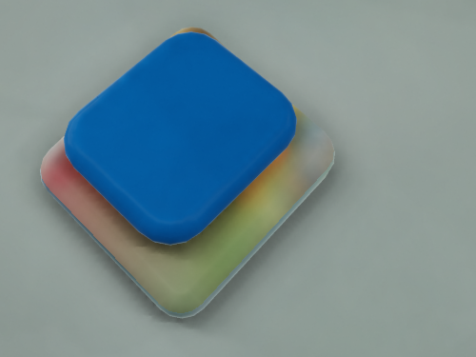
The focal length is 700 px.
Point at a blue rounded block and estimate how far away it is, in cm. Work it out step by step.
Location: (163, 140)
Edges: (103, 250), (263, 77)
Span in the image = √((263 − 103)² + (250 − 77)²) = 236 px
Actual span ≈ 11.4 cm
Depth = focal length × actual span / span in the image = 700 × 11.4 / 236 = 33.8 cm
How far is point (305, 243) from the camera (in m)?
0.361
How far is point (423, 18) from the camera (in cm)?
40.5
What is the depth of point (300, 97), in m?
0.390
